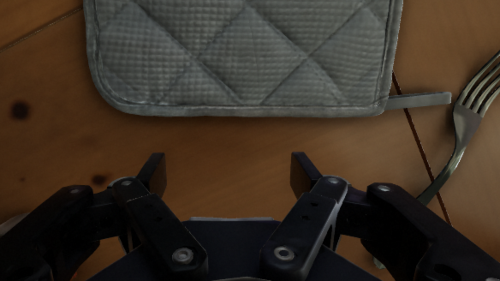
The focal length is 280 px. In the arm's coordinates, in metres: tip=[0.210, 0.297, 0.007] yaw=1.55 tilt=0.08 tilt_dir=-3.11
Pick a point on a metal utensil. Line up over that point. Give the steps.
Metal utensil: pixel (460, 114)
Going straight down, the gripper lands at: (228, 146)
Offset right in the image ≈ 0.168 m
Offset up in the image ≈ 0.024 m
Image right, in the arm's axes = (cos(yaw), sin(yaw)) = (cos(1.55), sin(1.55)) = (0.021, 1.000)
Image up, in the arm's axes = (-sin(yaw), cos(yaw)) = (-1.000, 0.021)
Move = offset right · image right + offset up · image up = 0.168 · (0.021, 1.000) + 0.024 · (-1.000, 0.021) = (-0.020, 0.169) m
Goal = tip + move = (0.210, 0.297) + (-0.020, 0.169) = (0.190, 0.466) m
Length of the move = √((-0.020)² + 0.169²) = 0.170 m
Lined up already (within 0.02 m)? 0.170 ≥ 0.02, so no
